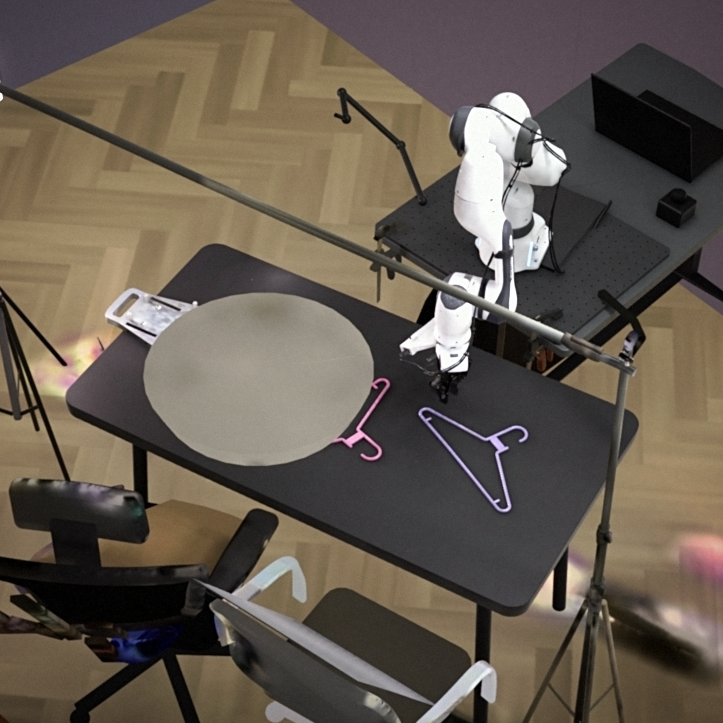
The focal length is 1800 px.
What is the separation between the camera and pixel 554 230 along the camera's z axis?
15.924 feet

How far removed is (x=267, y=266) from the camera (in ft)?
16.05

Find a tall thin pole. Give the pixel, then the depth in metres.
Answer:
(586, 677), 4.342 metres

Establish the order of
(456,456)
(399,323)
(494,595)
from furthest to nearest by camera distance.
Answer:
1. (399,323)
2. (456,456)
3. (494,595)

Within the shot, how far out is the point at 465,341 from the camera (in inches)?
169.04

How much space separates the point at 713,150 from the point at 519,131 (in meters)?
1.15

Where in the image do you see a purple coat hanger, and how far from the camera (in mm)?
[492,439], 4457 mm

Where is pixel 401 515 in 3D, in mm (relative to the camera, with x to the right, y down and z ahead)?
(96, 367, 4293)

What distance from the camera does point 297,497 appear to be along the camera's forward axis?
4.33 meters

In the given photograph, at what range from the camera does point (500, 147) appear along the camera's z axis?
4181 millimetres

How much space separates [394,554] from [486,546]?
220mm

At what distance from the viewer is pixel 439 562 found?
419.7 centimetres

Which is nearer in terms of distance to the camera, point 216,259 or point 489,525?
point 489,525

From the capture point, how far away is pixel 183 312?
4736 mm

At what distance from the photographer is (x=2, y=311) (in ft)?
15.93

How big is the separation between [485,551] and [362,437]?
0.45m

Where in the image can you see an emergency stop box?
(680,207)

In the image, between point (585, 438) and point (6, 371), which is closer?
point (585, 438)

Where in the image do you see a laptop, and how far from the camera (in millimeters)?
(646, 125), 4986 millimeters

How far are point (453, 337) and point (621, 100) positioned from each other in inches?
43.21

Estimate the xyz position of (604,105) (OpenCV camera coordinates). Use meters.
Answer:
(0.685, -0.721, 5.062)
